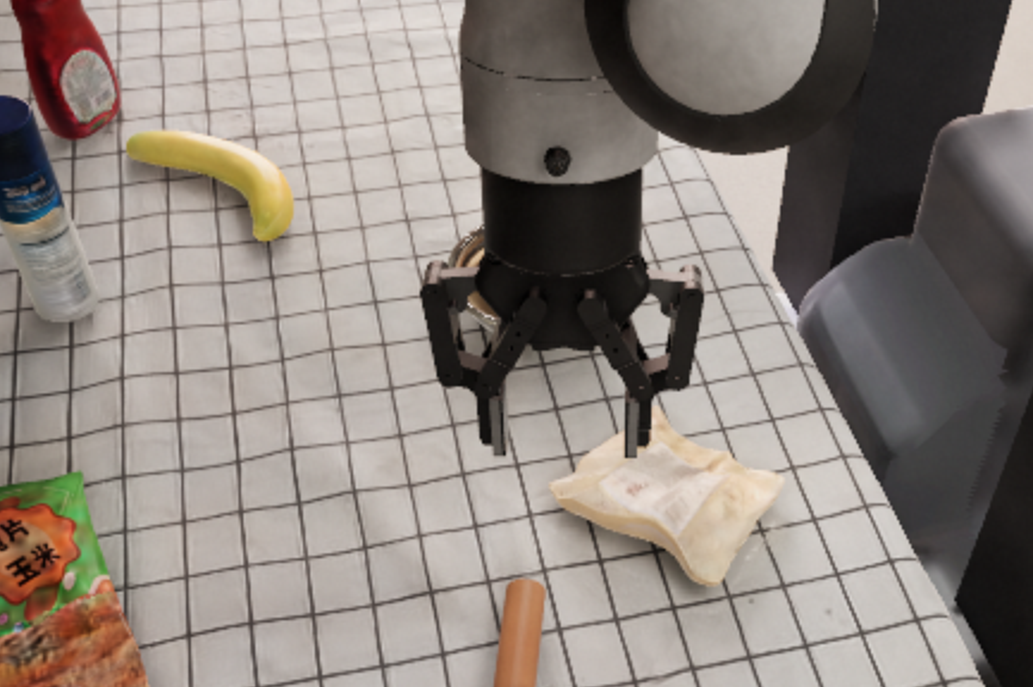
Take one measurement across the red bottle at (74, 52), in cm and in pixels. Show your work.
Real size ~ 6.7 cm
Endpoints: (26, 69), (104, 43)
Size in the image = sqrt((104 - 26)**2 + (69 - 43)**2) = 82 px
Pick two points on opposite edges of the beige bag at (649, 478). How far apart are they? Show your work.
Real size ~ 12.7 cm
Endpoints: (595, 448), (749, 535)
Size in the image = sqrt((749 - 595)**2 + (535 - 448)**2) = 177 px
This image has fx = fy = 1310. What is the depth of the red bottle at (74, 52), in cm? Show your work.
Distance from the camera = focal length * real size / size in the image = 1310 * 6.7 / 82 = 107.0 cm
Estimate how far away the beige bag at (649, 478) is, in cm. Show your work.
Distance from the camera = focal length * real size / size in the image = 1310 * 12.7 / 177 = 94.0 cm
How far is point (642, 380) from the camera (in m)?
0.658
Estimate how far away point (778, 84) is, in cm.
43.3
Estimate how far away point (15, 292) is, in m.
1.015
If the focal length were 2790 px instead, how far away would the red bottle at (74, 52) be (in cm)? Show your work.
Distance from the camera = focal length * real size / size in the image = 2790 * 6.7 / 82 = 228.0 cm
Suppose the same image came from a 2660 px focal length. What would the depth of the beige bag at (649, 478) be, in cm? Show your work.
Distance from the camera = focal length * real size / size in the image = 2660 * 12.7 / 177 = 190.9 cm
